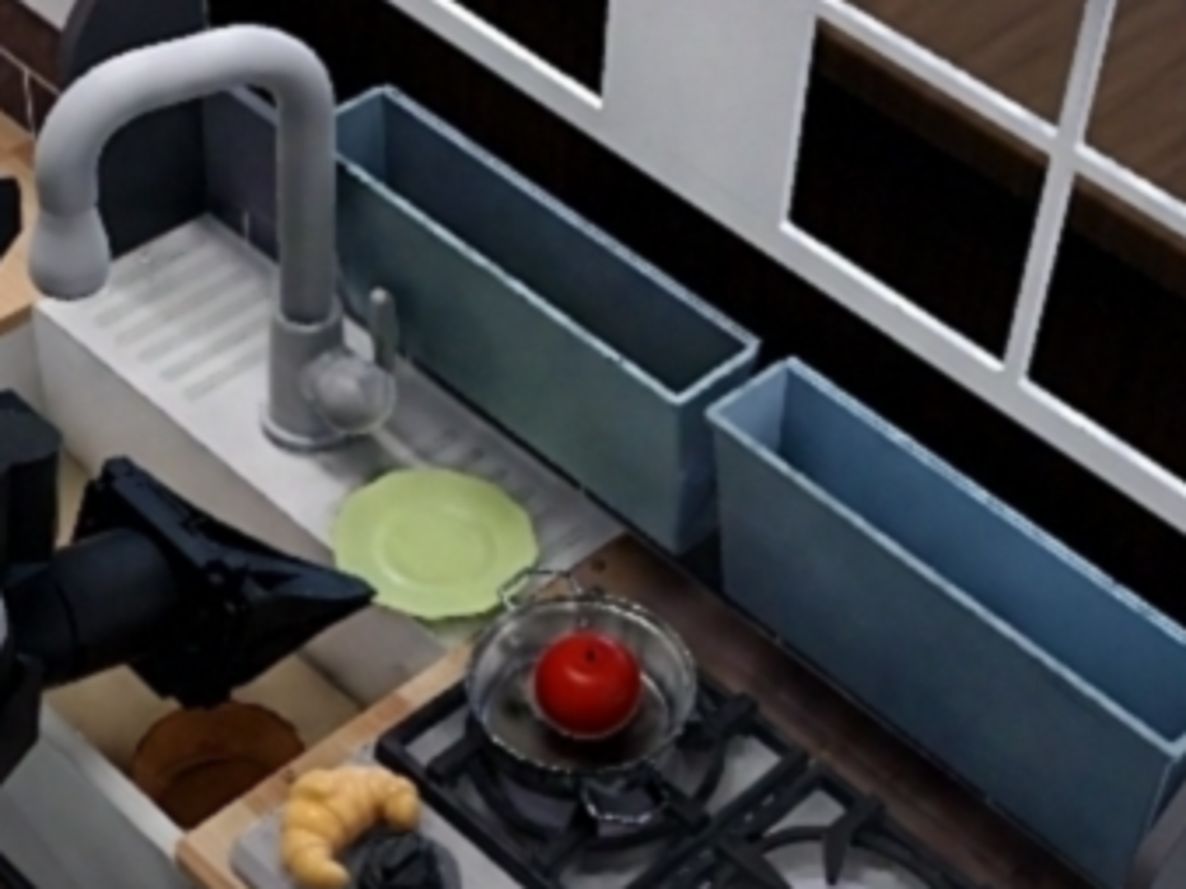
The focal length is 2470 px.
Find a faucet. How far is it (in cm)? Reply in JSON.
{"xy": [106, 92], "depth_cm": 103.2}
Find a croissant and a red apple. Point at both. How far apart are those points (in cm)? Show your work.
Croissant: pixel (313, 848), depth ≈ 101.8 cm
Red apple: pixel (593, 687), depth ≈ 104.4 cm
Offset in the image plane ≈ 13.0 cm
Depth offset = 104.4 - 101.8 = 2.6 cm
Distance = √(offset in the image plane² + depth offset²) = √(13.0² + 2.6²) = 13.3 cm
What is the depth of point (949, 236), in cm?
116.6
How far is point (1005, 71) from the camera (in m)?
1.130
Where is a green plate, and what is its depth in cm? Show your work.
Position in the image: (421, 516)
Edges: (332, 544), (538, 544)
Size in the image = 538 - 332 = 206 px
Real size ≈ 9.7 cm
Depth = focal length · real size / size in the image = 2470 · 9.7 / 206 = 116.3 cm
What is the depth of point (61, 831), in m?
1.137
